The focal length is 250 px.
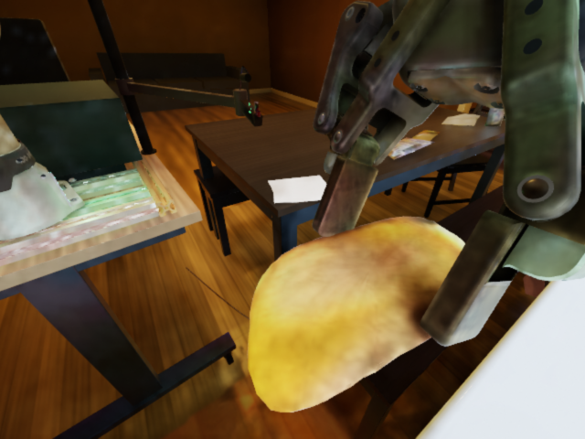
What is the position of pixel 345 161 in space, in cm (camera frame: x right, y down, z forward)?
(2.3, -2.5, 10.6)

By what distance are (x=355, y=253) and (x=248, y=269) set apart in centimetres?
148.3

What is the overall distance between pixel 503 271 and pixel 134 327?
4.913ft

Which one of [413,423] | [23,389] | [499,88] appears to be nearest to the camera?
[499,88]

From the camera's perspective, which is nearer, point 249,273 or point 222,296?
point 222,296

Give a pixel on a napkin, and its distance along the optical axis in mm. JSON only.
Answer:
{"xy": [283, 187], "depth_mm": 815}

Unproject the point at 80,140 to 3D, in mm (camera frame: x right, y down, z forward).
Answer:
(-551, -208, 700)

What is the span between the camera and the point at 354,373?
0.063 m

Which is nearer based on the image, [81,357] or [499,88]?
[499,88]

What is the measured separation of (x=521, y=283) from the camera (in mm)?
1414

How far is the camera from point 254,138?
47.72 inches

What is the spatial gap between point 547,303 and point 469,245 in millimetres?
174

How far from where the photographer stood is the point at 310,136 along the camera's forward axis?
1245mm

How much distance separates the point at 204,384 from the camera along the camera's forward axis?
1.030m

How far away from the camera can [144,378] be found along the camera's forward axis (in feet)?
2.713

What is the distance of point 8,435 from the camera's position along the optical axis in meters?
0.923

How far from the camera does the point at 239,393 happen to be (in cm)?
99.9
